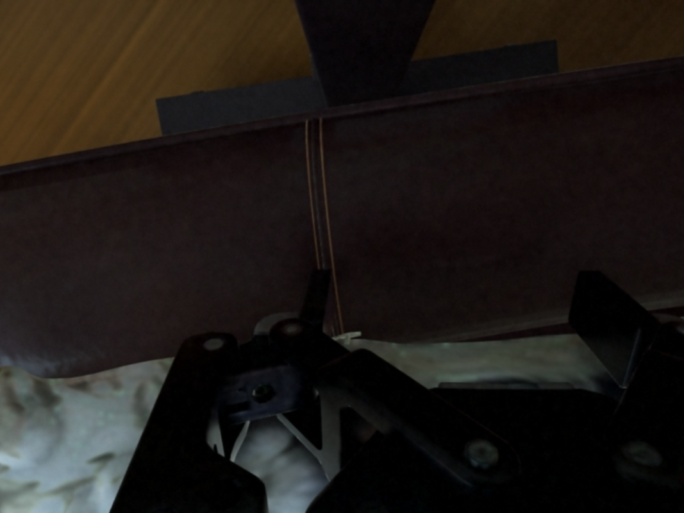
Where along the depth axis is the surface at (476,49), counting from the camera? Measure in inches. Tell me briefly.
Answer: Along the camera's viewing axis, the surface at (476,49) is 31.6 inches out.
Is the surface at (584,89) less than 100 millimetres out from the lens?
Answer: no
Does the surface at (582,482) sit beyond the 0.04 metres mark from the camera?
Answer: yes
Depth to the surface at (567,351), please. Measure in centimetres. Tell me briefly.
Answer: The distance from the camera to the surface at (567,351) is 15.5 centimetres.
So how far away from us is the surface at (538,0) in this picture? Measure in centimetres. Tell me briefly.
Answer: From where the picture was taken, the surface at (538,0) is about 78.8 centimetres away.
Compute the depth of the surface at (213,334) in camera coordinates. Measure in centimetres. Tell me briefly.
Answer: Relative to the camera, the surface at (213,334) sits at a depth of 11.3 centimetres.
